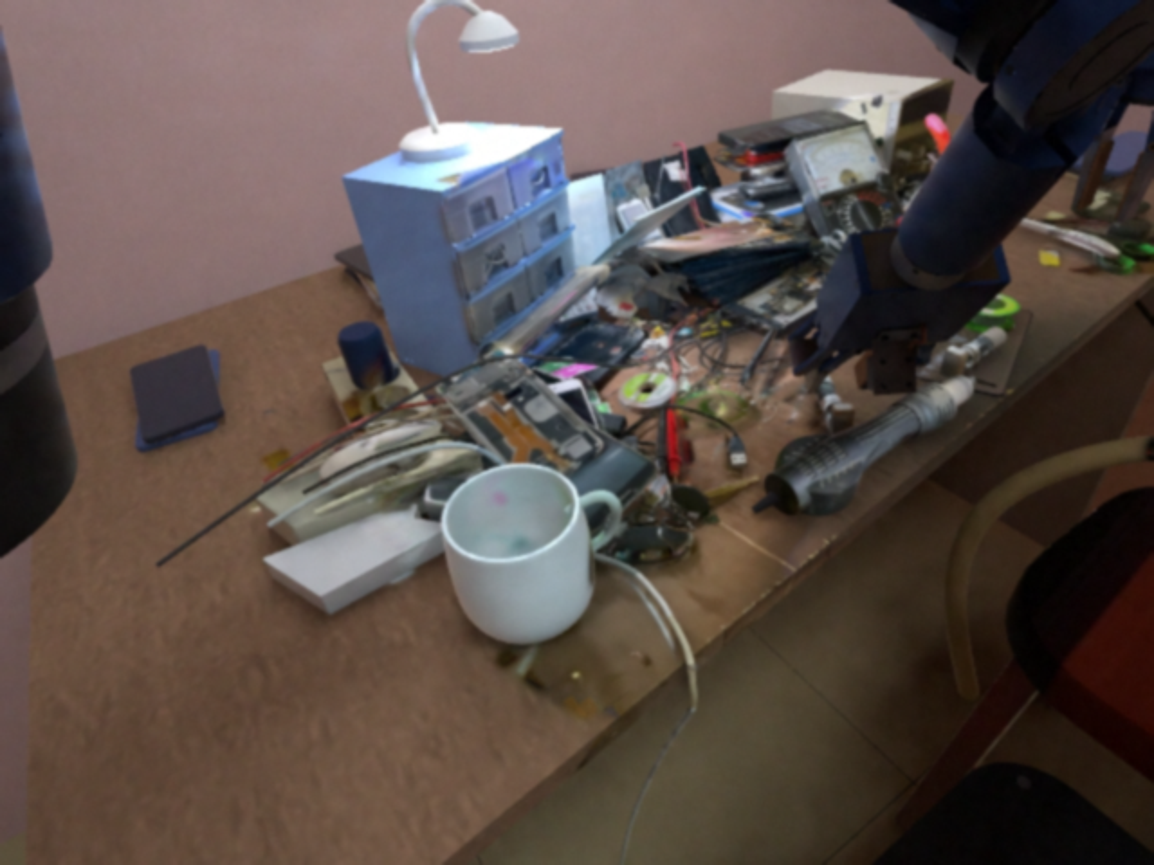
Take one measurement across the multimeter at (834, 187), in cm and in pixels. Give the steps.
Actual span ≈ 10.6 cm
Endpoints: (804, 200), (885, 165)
Apparent span = √((885 − 804)² + (200 − 165)²) = 88 px
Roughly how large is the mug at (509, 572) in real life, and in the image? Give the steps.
Actual span ≈ 11.1 cm
Endpoints: (486, 634), (549, 468)
Apparent span = √((549 − 486)² + (634 − 468)²) = 178 px
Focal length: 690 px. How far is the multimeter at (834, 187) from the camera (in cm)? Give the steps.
Distance from the camera = focal length × actual span / apparent span = 690 × 10.6 / 88 = 83.1 cm
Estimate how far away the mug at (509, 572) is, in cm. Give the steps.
Distance from the camera = focal length × actual span / apparent span = 690 × 11.1 / 178 = 43.0 cm
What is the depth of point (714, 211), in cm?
86.3
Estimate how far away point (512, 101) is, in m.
0.999
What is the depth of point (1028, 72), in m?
0.243
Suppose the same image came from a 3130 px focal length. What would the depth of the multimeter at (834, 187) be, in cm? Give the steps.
Distance from the camera = focal length × actual span / apparent span = 3130 × 10.6 / 88 = 377.0 cm
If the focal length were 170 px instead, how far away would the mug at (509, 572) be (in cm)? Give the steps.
Distance from the camera = focal length × actual span / apparent span = 170 × 11.1 / 178 = 10.6 cm
